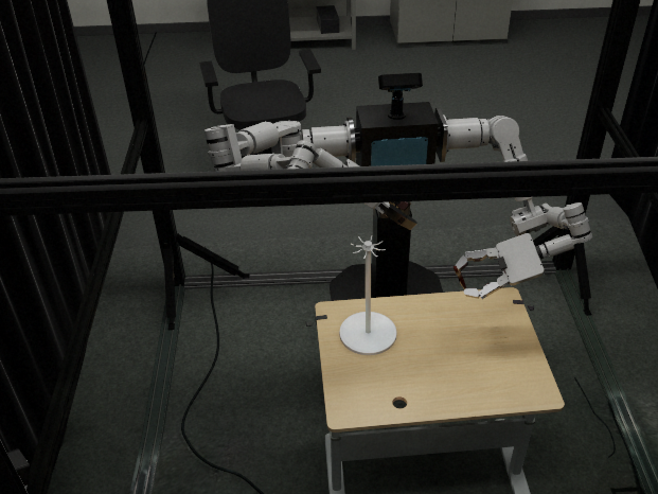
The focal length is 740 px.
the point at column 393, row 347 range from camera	9 ft
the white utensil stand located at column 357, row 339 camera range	9 ft
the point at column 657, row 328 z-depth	12 ft
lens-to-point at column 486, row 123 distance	9 ft
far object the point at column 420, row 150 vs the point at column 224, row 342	the point at column 224, row 342
